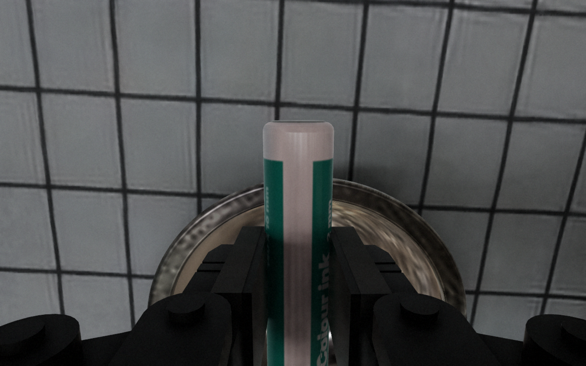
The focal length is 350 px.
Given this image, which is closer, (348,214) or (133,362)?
(133,362)

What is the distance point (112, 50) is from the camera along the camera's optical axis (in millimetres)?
162

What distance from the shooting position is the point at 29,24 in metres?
0.16

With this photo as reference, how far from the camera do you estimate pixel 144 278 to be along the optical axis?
189 mm

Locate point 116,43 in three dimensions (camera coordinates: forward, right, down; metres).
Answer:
(0.161, -0.082, -0.065)

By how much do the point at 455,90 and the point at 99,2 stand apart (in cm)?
17.0

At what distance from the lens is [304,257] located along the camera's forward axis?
0.08 m

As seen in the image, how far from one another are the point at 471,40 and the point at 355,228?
104 mm

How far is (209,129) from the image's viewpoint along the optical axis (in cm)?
17.1

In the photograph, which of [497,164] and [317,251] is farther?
[497,164]

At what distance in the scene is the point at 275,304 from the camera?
0.08 metres

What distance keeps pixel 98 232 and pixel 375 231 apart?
0.470 ft

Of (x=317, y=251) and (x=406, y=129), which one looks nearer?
(x=317, y=251)

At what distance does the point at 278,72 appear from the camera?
0.17m

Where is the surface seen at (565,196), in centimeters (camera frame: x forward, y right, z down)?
(18.0, 14.1, 0.7)

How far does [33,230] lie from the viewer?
18.3 centimetres

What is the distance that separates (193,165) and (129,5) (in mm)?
77
